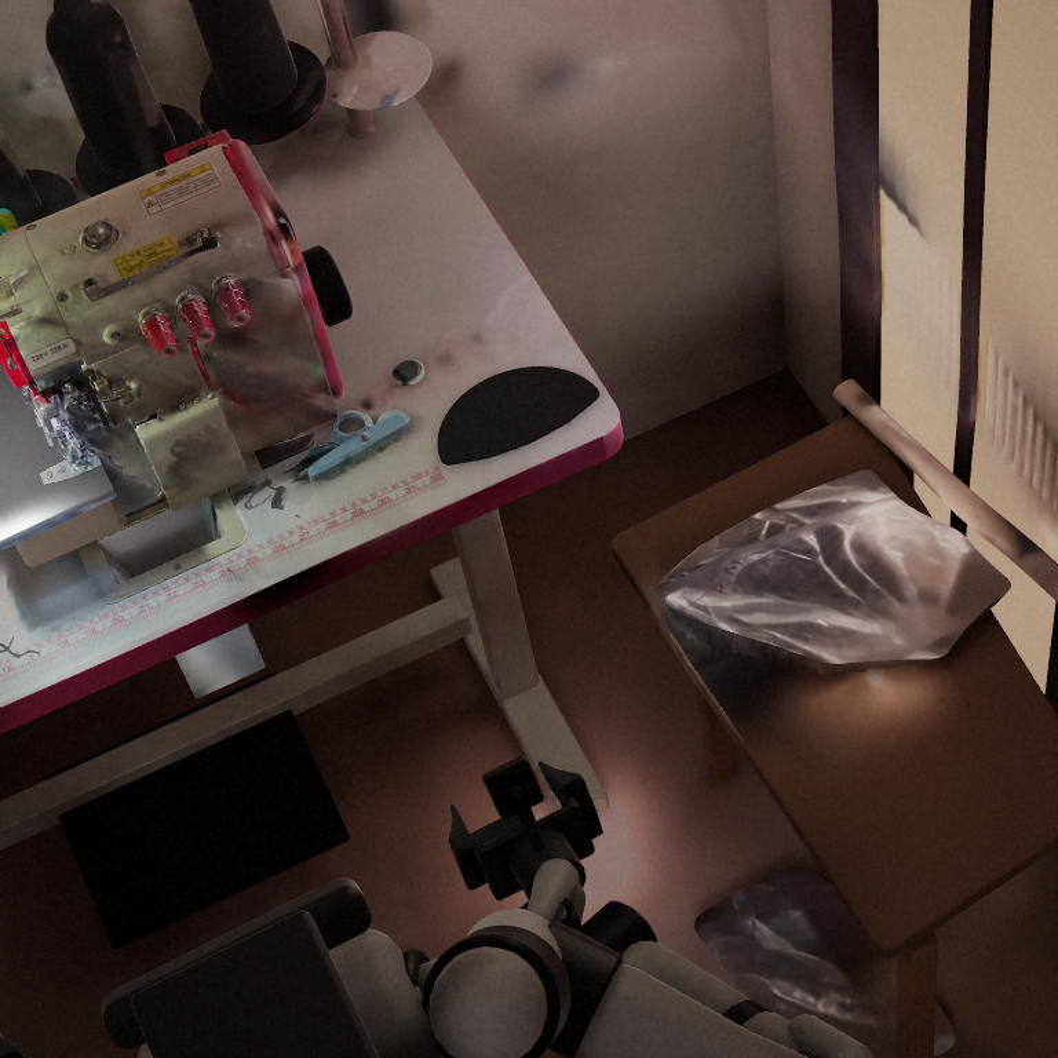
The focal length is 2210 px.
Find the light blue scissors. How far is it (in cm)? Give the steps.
Location: (340, 444)
Opposite edges: (288, 472), (394, 410)
Size in pixels = sqrt((394 - 288)^2 + (472 - 410)^2) = 123 px
Actual size: about 11.1 cm
Distance = focal length * actual size / size in pixels = 2210 * 11.1 / 123 = 199.4 cm
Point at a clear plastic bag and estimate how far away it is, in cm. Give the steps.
Location: (777, 588)
Opposite edges: (722, 648), (958, 530)
Size in pixels = sqrt((958 - 722)^2 + (648 - 530)^2) = 264 px
Actual size: about 25.7 cm
Distance = focal length * actual size / size in pixels = 2210 * 25.7 / 264 = 215.1 cm
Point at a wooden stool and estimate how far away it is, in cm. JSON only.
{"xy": [849, 768], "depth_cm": 207.5}
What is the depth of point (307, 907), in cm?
139.5
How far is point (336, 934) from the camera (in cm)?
139.4
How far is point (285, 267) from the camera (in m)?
1.863
